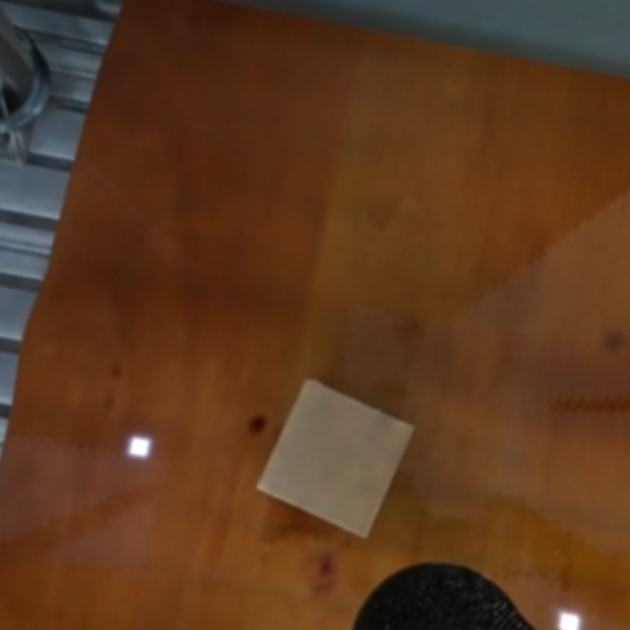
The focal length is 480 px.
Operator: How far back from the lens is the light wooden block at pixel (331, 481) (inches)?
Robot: 8.7
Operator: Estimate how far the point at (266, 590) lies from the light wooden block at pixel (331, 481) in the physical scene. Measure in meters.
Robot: 0.105
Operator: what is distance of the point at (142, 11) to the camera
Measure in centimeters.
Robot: 34.7
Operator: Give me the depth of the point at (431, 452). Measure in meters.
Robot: 0.283
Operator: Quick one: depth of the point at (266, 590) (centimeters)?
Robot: 27.0
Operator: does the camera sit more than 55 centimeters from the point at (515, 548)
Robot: No.
